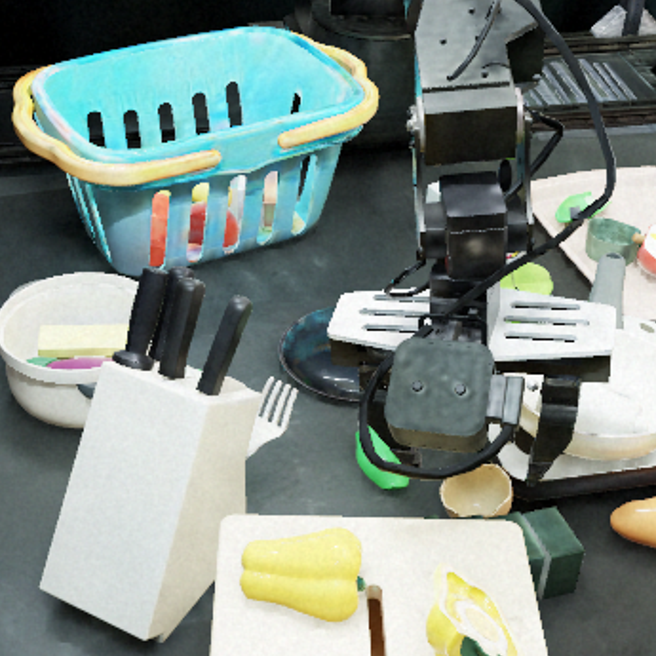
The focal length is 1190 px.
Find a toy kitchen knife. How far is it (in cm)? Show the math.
Pixel: (187, 295)
Edge pixels: (170, 380), (192, 279)
Size in the image = √((192 - 170)² + (380 - 279)²) = 103 px
Actual size ≈ 5.6 cm
Distance from the camera = focal length · actual size / size in the image = 1190 · 5.6 / 103 = 64.7 cm
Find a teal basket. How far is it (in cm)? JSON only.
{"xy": [232, 54], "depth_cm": 102.7}
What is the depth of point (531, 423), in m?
0.73
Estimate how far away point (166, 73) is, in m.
1.01
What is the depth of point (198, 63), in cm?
101.8
